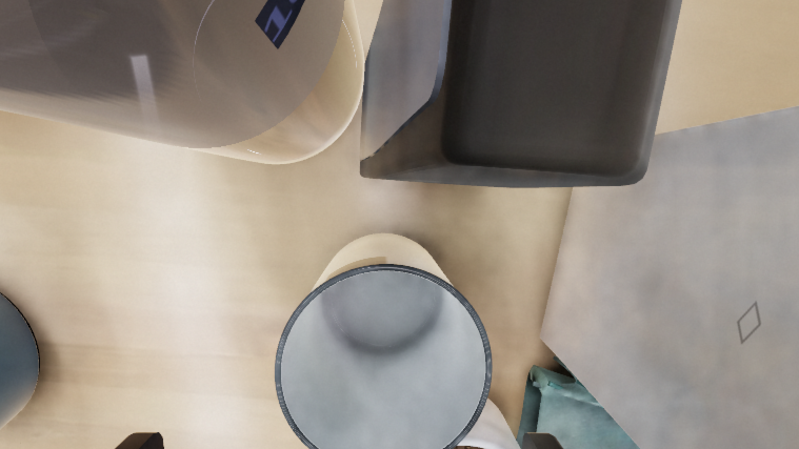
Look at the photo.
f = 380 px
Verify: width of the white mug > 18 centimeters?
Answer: Nope
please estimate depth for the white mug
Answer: Roughly 19.5 centimeters
